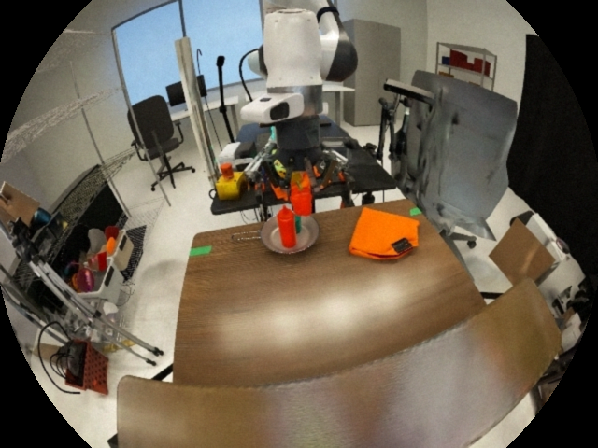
The real-world distance between the red basket near (102, 357) and the silver pan near (271, 235) is approximately 140.8 centimeters.
The direct distance between the bar clamp near (264, 210) and the spot at (248, 236) works out to 16.3 centimeters.
The distance from the camera to the bar clamp near (264, 210) is 64.7 centimeters.
Comparing how far the silver pan near (271, 235) and the spot at (454, 172) are from the camera, the farther is the spot at (454, 172).
The scene depth at the orange folded cloth near (381, 237) is 44.2 centimeters.
The actual distance between the spot at (354, 326) and the spot at (454, 172) is close to 73.4 centimeters.
